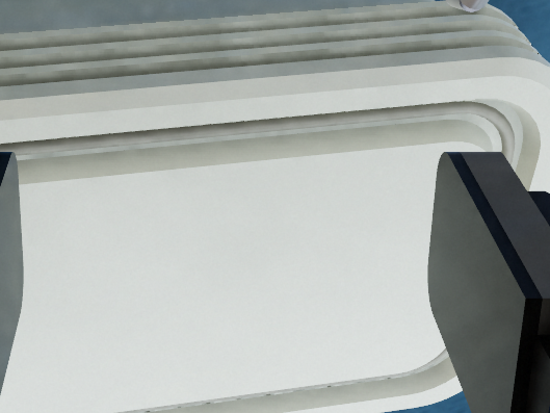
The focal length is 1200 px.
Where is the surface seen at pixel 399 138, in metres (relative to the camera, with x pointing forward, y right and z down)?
(0.283, 0.029, -0.016)

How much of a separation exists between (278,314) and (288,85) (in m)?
0.069

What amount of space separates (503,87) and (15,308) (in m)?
0.163

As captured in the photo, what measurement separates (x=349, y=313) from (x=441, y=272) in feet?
0.546

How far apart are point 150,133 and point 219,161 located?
0.017 m

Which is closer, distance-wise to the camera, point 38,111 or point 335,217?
point 38,111

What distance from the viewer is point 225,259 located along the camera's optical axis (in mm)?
290

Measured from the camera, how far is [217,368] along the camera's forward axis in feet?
1.035

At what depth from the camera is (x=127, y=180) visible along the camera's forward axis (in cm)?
26.6

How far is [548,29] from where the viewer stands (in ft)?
1.249

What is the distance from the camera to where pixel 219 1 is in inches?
12.12

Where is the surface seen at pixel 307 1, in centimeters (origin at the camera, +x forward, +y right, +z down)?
(30.9, 0.8, -5.3)

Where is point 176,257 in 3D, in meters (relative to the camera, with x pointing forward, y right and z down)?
(0.286, -0.023, 0.012)

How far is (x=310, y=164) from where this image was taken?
10.95 inches

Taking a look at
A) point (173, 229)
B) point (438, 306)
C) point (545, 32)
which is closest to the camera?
point (438, 306)

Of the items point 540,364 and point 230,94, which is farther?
point 230,94

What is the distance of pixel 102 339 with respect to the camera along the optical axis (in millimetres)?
297

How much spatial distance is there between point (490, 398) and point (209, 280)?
0.554ft

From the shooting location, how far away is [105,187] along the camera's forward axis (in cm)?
26.6

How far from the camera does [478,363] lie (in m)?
0.133

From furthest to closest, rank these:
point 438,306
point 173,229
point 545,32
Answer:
point 545,32 > point 173,229 > point 438,306

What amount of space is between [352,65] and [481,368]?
14.7cm
